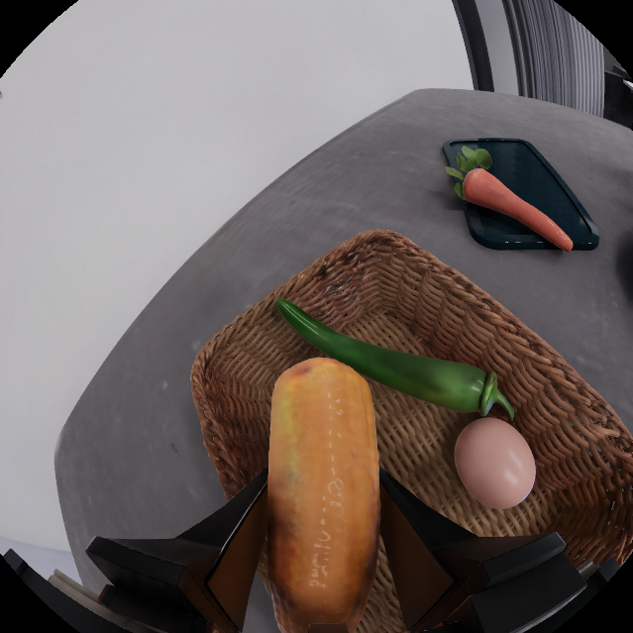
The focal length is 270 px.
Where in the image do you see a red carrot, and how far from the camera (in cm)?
(481, 191), 22.1 cm

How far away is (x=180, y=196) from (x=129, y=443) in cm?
38.0

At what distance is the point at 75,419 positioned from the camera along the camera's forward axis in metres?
0.336

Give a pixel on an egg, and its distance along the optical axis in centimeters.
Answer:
(491, 451), 10.5 centimeters

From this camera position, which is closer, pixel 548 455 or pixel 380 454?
pixel 548 455

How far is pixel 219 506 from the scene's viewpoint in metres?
0.184

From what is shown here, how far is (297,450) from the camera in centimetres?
8.5

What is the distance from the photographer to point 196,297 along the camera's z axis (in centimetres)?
35.9

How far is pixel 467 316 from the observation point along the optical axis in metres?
0.150

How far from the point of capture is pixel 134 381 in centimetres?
31.7

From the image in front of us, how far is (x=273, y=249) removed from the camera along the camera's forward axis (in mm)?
350

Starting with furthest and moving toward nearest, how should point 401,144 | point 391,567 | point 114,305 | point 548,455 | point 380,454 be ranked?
1. point 401,144
2. point 114,305
3. point 380,454
4. point 548,455
5. point 391,567

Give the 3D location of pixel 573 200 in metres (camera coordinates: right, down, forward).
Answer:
(0.308, -0.139, 0.201)

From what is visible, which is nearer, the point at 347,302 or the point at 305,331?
the point at 305,331

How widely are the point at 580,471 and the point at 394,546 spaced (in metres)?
0.121

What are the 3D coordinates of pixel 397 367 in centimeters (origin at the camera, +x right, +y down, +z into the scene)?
(5.0, 3.1, 16.1)

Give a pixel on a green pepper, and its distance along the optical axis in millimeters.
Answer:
(400,368), 160 millimeters

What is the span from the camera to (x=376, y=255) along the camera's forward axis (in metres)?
0.205

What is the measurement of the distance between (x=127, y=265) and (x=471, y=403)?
48.1 centimetres

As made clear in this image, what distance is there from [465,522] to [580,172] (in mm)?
467

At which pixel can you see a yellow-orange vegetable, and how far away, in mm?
(323,503), 72 mm
